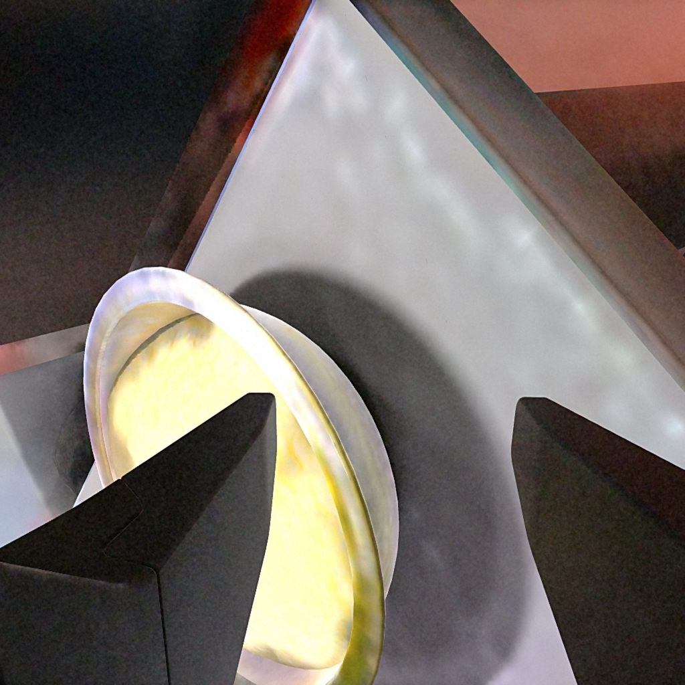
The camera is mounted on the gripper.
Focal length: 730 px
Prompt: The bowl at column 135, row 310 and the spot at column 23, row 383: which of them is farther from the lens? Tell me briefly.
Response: The spot at column 23, row 383, by depth.

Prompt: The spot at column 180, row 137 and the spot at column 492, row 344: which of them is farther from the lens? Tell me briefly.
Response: The spot at column 180, row 137, by depth.

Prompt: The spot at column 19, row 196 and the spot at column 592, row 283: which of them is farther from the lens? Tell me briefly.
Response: The spot at column 19, row 196, by depth.

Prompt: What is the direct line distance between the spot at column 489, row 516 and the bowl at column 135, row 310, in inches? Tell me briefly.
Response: My estimate is 5.8 inches.

